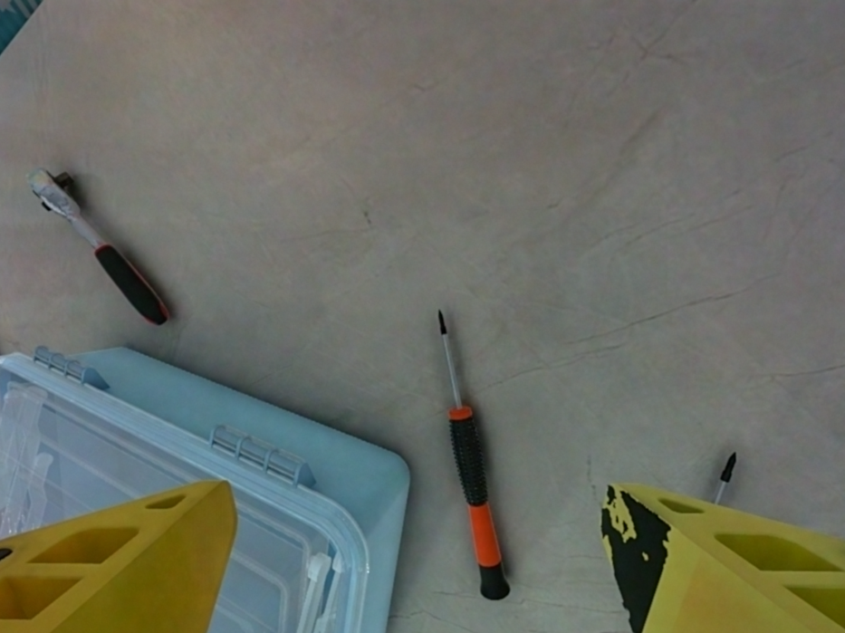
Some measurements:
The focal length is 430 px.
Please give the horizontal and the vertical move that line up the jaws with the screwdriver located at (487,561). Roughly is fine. 4 centimetres right / 11 centimetres down
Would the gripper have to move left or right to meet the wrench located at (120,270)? left
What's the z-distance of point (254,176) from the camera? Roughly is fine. 24 centimetres
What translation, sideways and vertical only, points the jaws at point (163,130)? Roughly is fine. 15 centimetres left / 8 centimetres up
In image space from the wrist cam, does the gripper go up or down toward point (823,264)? up
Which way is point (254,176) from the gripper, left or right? left
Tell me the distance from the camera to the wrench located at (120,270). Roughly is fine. 29 centimetres
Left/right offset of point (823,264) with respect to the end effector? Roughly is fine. 14 centimetres right
